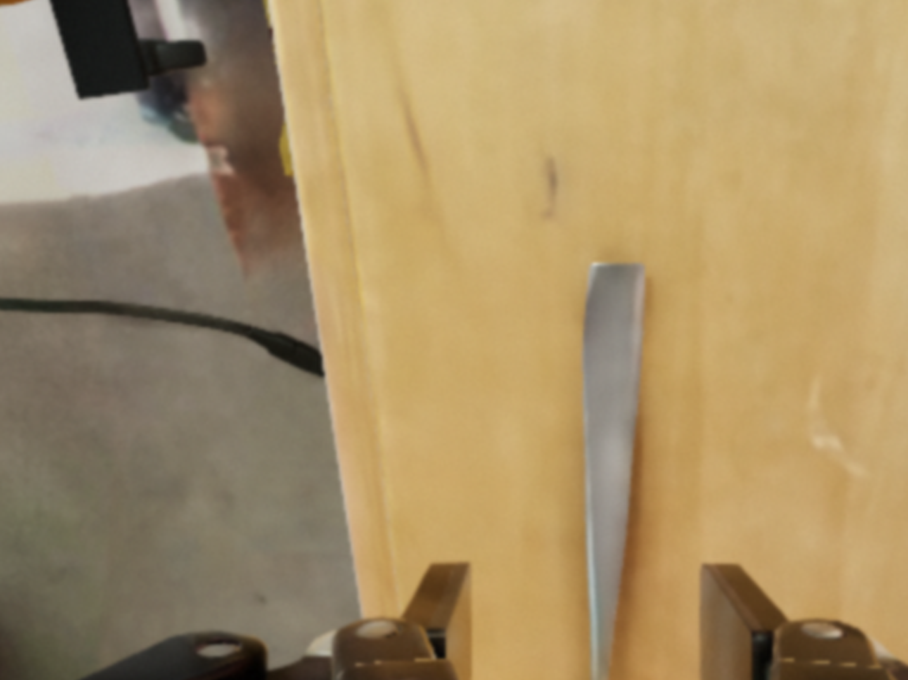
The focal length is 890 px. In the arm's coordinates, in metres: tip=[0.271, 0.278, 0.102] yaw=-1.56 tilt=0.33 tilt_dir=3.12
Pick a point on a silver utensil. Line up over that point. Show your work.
Silver utensil: at (608, 446)
Spot straight below the gripper: (569, 422)
Error right in the picture ≈ 0.010 m
Error up in the picture ≈ -0.004 m
Picture right, in the arm's axes = (cos(yaw), sin(yaw)) = (cos(-1.56), sin(-1.56)) = (0.011, -1.000)
Picture up, in the arm's axes = (-sin(yaw), cos(yaw)) = (1.000, 0.011)
Move = error right × picture right + error up × picture up = 0.010 × (0.011, -1.000) + (-0.004) × (1.000, 0.011) = (-0.004, -0.010) m
Target = tip + move = (0.271, 0.278) + (-0.004, -0.010) = (0.267, 0.268) m
Distance to move = √((-0.004)² + (-0.010)²) = 0.011 m
Lined up already (within 0.02 m)? 0.011 < 0.02, so yes
